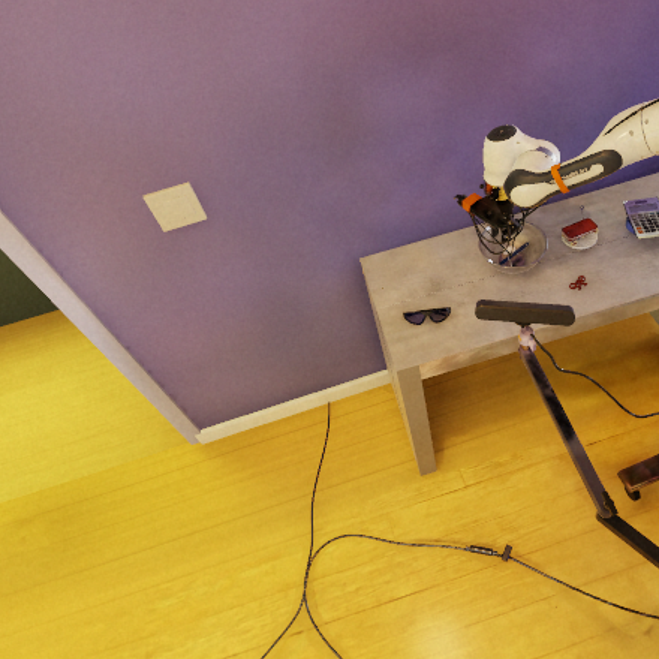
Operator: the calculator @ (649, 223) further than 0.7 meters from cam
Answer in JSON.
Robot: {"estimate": true}
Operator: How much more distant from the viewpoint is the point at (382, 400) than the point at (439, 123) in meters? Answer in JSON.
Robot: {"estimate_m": 0.89}
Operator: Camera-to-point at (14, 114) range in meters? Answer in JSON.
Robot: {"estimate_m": 1.19}
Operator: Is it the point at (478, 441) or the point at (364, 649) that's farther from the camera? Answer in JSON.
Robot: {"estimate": "point at (478, 441)"}
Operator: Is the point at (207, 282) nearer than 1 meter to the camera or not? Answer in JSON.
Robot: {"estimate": false}
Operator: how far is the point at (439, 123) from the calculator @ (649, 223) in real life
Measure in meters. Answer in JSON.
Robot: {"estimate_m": 0.70}
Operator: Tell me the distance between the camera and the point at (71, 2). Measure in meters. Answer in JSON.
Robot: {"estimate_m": 1.05}
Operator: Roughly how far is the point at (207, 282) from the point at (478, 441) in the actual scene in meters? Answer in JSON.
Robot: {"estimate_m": 1.19}
